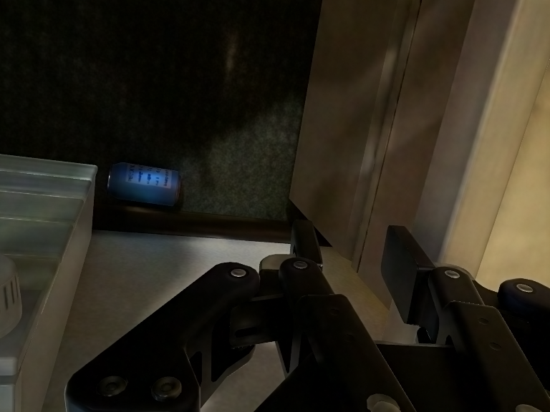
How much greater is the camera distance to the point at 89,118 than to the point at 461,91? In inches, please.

23.7 inches

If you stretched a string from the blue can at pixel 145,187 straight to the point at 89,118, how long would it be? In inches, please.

6.1 inches

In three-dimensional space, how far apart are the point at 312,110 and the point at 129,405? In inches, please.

26.8 inches

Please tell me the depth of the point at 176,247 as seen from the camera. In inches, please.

28.0 inches

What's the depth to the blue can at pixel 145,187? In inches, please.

29.6 inches

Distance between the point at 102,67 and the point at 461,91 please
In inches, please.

27.9 inches

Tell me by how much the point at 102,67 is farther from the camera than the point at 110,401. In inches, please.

25.8 inches

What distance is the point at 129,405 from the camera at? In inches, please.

2.9 inches

